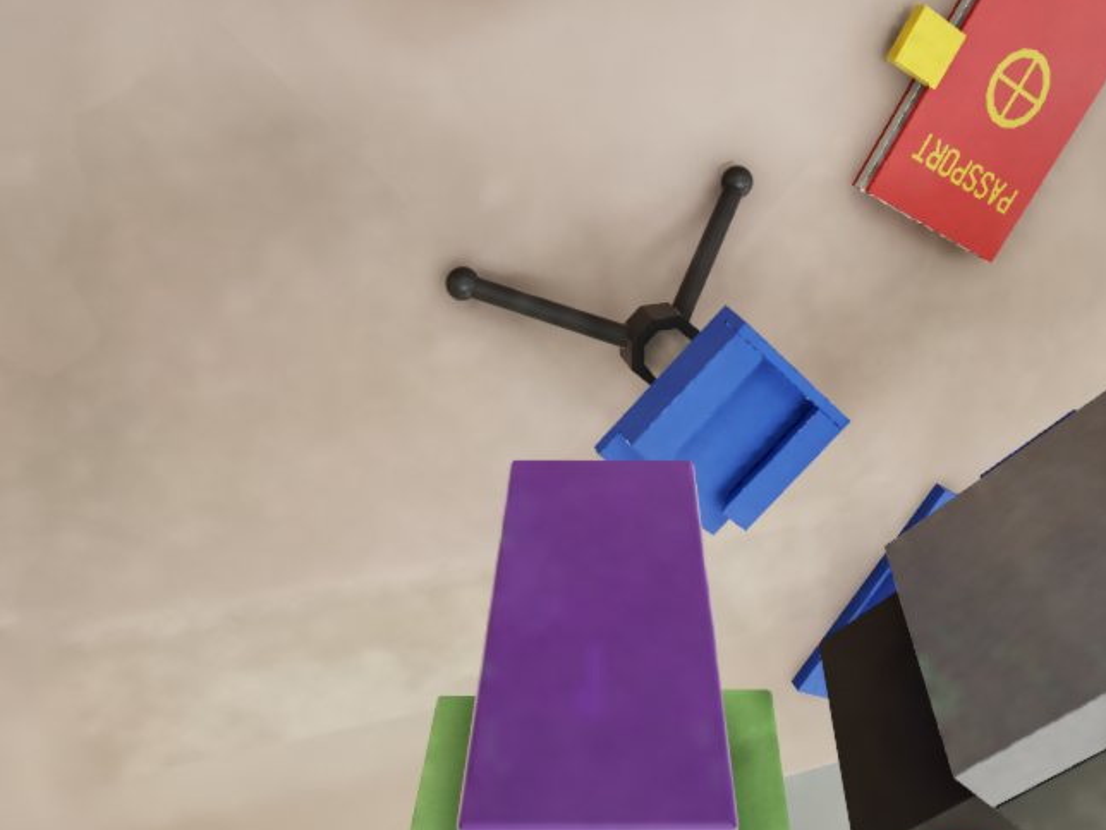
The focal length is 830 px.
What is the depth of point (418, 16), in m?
0.291
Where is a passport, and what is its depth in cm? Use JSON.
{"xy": [966, 153], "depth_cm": 37.6}
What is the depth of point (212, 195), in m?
0.292
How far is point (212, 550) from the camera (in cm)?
34.5
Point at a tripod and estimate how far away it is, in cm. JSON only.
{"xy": [734, 382], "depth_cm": 25.1}
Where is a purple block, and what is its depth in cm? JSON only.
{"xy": [622, 758], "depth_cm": 8.1}
